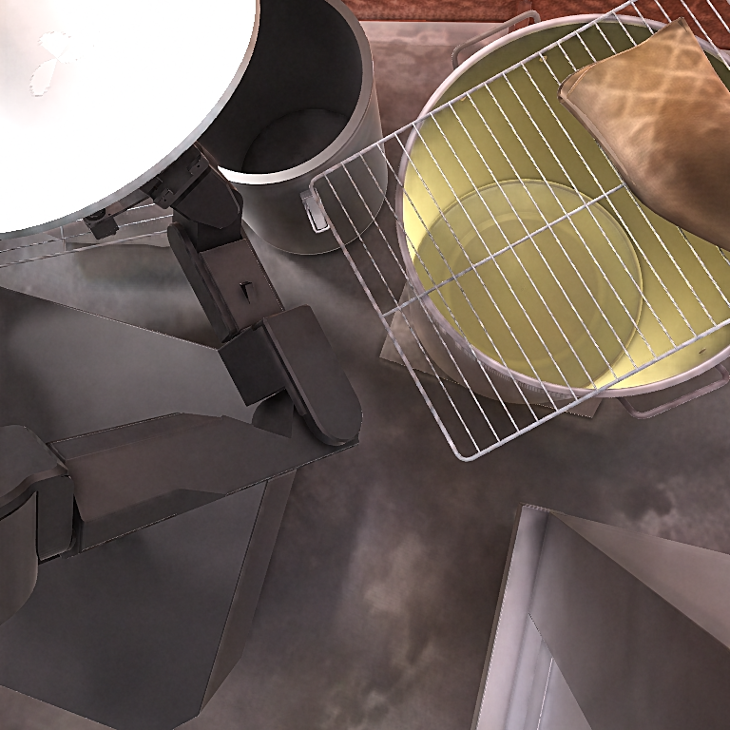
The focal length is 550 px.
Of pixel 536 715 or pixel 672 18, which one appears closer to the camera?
pixel 536 715

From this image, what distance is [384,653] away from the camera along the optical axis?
41.96 inches

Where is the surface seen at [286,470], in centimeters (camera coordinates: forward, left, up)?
(57.4, 8.1, -10.9)

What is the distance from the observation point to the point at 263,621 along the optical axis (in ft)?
3.594

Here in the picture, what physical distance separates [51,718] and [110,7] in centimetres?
127.7

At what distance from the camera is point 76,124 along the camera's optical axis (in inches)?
15.46

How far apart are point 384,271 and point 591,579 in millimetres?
701

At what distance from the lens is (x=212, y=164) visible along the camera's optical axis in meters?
0.573

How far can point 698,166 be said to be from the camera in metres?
0.588

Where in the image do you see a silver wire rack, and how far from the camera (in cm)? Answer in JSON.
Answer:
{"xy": [340, 241], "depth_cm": 66.7}

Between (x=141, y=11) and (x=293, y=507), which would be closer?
(x=141, y=11)

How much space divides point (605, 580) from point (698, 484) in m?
0.577

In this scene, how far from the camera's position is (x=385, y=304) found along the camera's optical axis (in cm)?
112.4

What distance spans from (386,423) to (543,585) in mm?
418

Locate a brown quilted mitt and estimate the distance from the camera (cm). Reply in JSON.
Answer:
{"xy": [673, 116], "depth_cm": 60.4}

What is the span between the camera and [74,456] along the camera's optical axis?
17.13 inches

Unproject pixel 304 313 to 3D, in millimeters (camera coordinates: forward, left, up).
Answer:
(648, 71, 61)

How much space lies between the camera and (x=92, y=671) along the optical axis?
0.862m

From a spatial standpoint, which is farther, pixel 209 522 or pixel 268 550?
pixel 268 550
